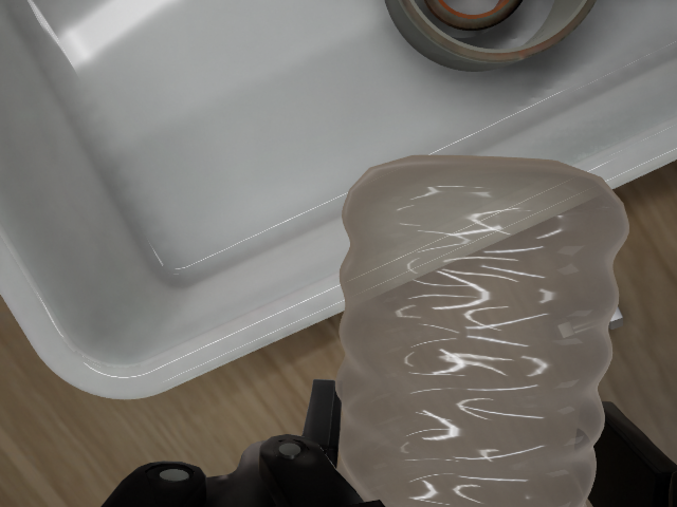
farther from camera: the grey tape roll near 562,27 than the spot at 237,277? no
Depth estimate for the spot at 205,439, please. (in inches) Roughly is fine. ~13 inches
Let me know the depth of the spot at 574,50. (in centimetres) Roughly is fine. ~29 centimetres
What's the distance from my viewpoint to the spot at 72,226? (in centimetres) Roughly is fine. ~26 centimetres
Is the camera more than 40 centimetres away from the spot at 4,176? no
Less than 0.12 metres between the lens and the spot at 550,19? no
